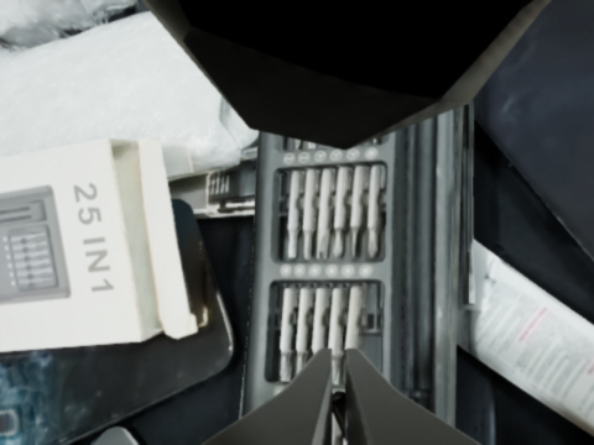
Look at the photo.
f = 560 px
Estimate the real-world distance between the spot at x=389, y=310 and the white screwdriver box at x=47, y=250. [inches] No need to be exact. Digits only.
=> 5
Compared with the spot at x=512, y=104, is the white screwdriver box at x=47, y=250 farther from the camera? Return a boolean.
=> true
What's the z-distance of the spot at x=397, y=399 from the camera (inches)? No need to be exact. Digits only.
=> 3
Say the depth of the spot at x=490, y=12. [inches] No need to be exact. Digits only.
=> 1
